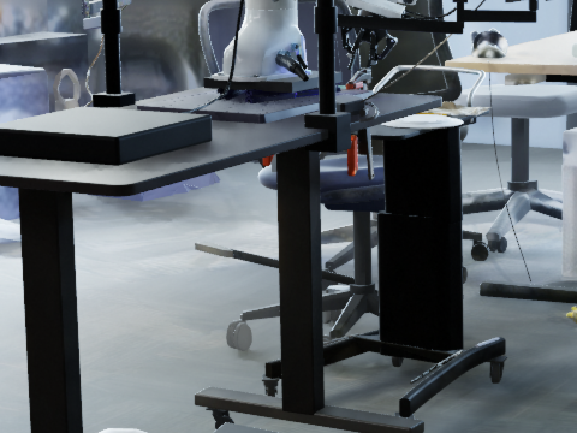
(1) Which of the flat black box at column 70, row 136 or pixel column 248, row 36 is the shorter distance from the camera?
Solution: the flat black box at column 70, row 136
(2) At what distance from the camera does pixel column 331, row 25 appear? I need it in m.
Solution: ~3.59 meters
(3) Figure out whether pixel column 47, row 128 or pixel column 253, row 15 is nearer the camera.
Solution: pixel column 47, row 128
(4) depth from camera for pixel column 3, row 131
I need it in m.
Solution: ~3.35 meters
